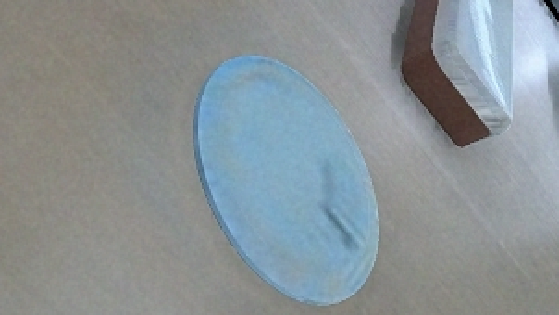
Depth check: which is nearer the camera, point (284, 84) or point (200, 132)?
point (200, 132)

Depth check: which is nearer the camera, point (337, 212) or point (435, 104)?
point (337, 212)

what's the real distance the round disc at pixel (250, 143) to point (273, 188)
~0.5 in

